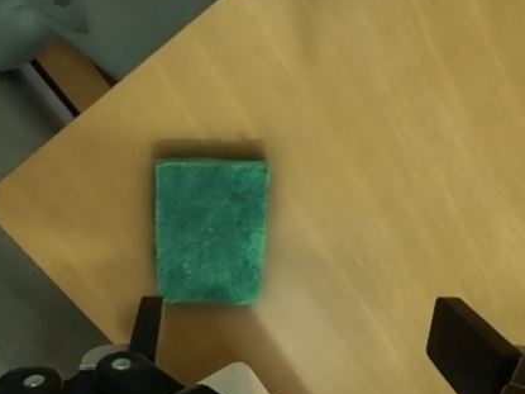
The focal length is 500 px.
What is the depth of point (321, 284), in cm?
30.9
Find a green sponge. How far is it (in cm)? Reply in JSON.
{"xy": [214, 198], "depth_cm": 27.1}
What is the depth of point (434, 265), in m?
0.307
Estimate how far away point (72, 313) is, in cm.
47.4
